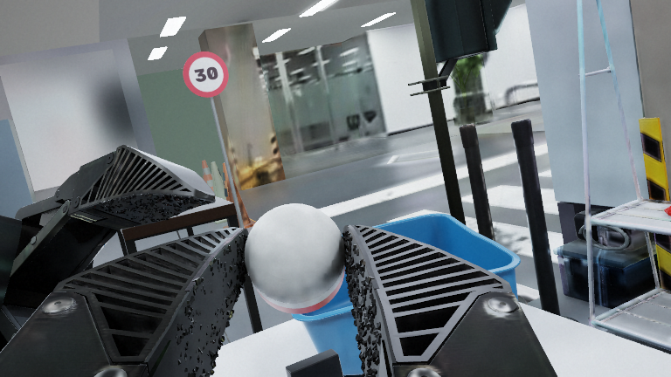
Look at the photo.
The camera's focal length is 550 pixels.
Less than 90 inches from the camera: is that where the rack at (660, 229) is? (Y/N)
Y

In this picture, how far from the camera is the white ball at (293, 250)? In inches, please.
5.3 inches

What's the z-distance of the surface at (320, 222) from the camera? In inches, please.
5.6 inches

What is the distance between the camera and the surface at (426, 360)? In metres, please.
0.087 metres

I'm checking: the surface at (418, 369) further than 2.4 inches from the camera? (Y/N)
Y

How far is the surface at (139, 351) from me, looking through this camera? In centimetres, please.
9.3 centimetres

